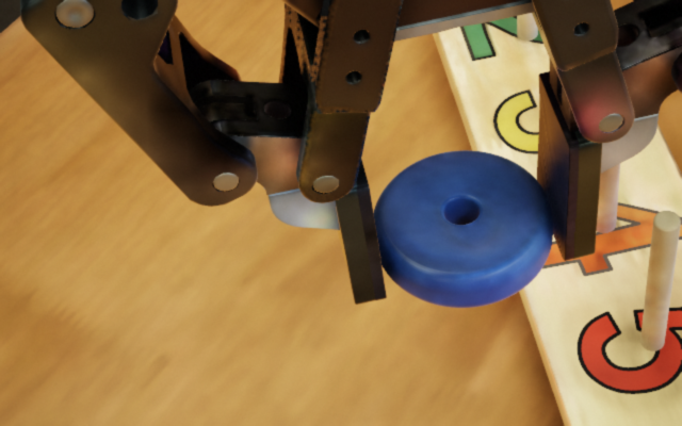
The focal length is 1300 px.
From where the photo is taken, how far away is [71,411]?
1.178 ft

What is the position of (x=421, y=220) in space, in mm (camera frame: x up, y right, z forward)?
(-2, 17, 276)

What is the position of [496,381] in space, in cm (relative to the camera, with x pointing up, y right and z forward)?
(-4.5, 4.2, 35.0)

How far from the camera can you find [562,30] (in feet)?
0.71

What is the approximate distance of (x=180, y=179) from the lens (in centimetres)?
23.3

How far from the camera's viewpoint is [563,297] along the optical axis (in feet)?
1.15

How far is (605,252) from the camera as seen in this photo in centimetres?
35.9

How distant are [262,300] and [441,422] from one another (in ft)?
0.22

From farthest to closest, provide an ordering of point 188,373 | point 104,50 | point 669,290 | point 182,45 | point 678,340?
point 188,373 > point 678,340 > point 669,290 > point 182,45 > point 104,50

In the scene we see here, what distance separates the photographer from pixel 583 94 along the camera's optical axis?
23.5 cm

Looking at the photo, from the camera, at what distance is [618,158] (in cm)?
25.9

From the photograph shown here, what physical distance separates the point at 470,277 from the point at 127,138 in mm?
190

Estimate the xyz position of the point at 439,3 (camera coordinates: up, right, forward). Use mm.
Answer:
(35, 16, 216)

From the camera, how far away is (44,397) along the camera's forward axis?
0.36 metres

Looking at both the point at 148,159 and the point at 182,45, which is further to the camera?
the point at 148,159

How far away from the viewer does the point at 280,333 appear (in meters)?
0.37

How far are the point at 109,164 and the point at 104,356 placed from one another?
0.07 meters

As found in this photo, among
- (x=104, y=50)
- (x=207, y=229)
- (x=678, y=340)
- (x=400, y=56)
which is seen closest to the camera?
(x=104, y=50)

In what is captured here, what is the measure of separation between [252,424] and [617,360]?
0.322ft

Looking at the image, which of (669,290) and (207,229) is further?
(207,229)

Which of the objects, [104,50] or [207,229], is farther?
[207,229]

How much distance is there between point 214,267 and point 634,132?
0.17 m

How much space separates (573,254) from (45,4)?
0.13 m
